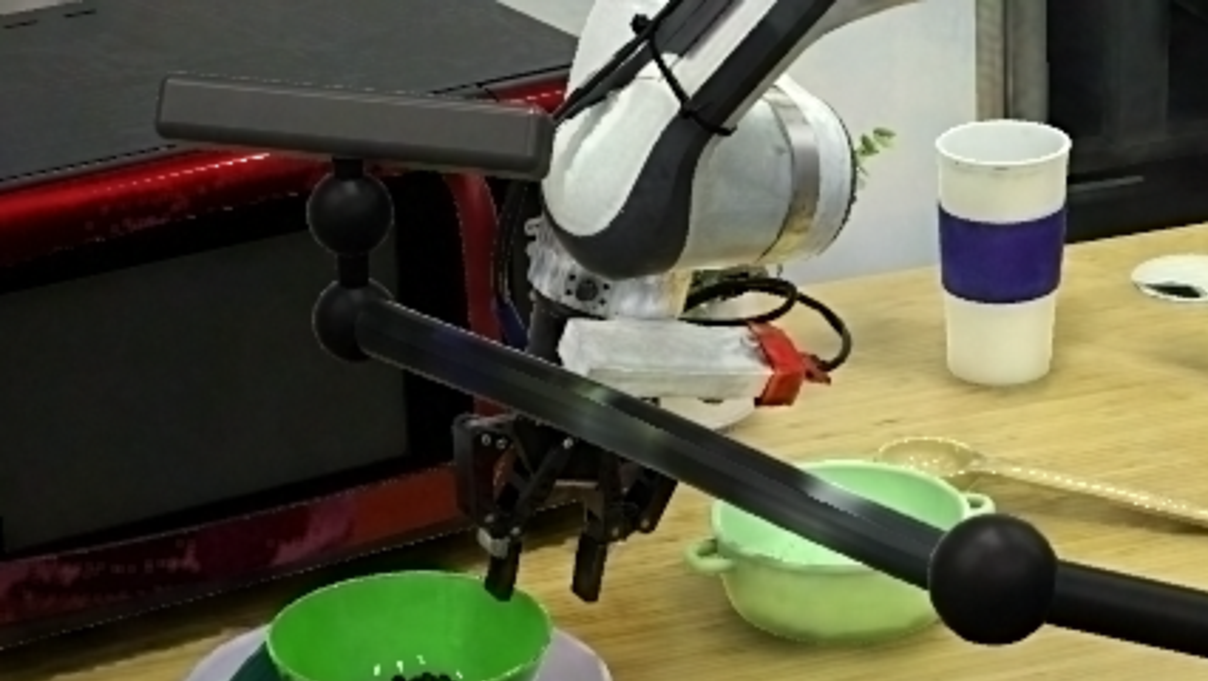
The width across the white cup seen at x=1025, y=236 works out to 0.3ft.
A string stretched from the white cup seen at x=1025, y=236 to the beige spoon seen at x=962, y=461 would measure 0.6ft.
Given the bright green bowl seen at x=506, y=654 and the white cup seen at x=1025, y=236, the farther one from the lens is the white cup.
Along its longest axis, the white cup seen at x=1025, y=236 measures 0.6ft.
